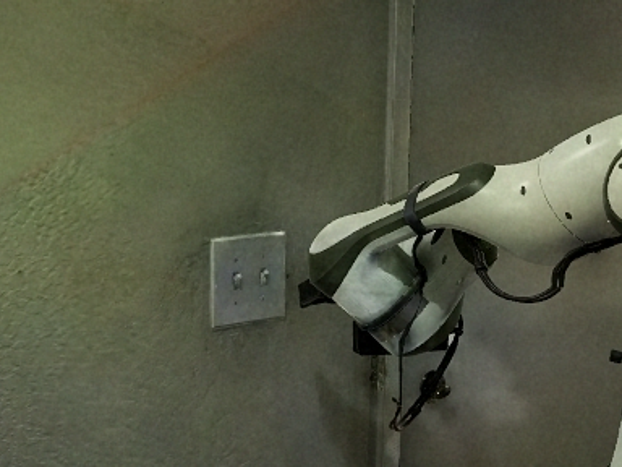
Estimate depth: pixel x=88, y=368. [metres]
I'd say 1.53 m.

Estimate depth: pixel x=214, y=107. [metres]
I'd say 1.60 m.

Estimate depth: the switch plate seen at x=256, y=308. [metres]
I'd say 1.68 m.

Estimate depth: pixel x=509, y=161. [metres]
I'd say 1.97 m.

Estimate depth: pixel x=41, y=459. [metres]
I'd say 1.51 m.

